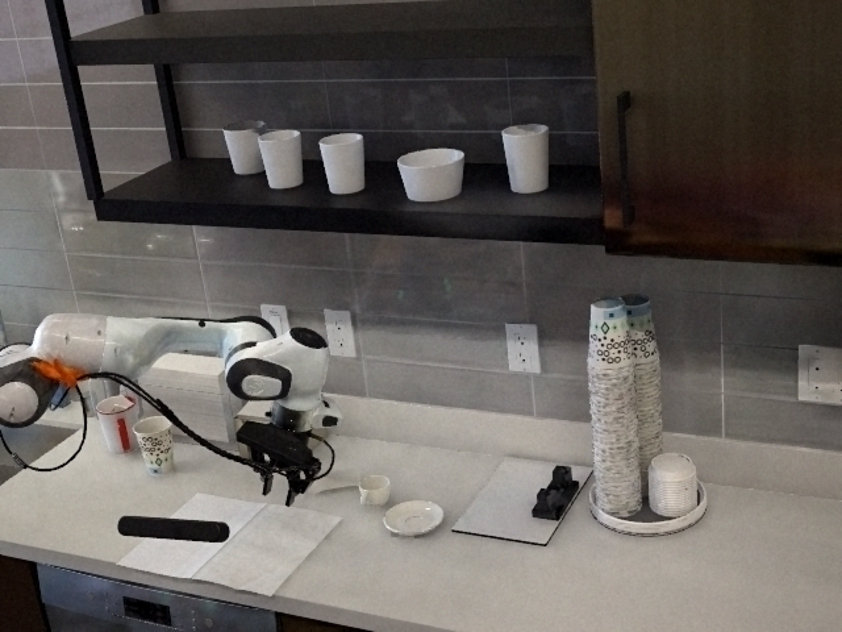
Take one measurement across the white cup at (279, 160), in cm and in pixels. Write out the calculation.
Real size ≈ 7.3 cm
Edge pixels: (264, 163), (301, 156)
Apparent size = sqrt((301 - 264)^2 + (163 - 156)^2) = 38 px
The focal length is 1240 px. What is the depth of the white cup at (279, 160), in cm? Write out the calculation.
Distance from the camera = focal length * real size / apparent size = 1240 * 7.3 / 38 = 238.2 cm
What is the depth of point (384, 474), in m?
2.70
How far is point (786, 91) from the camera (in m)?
1.85
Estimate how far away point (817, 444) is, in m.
2.40
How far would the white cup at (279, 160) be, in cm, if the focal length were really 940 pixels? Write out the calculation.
Distance from the camera = focal length * real size / apparent size = 940 * 7.3 / 38 = 180.6 cm
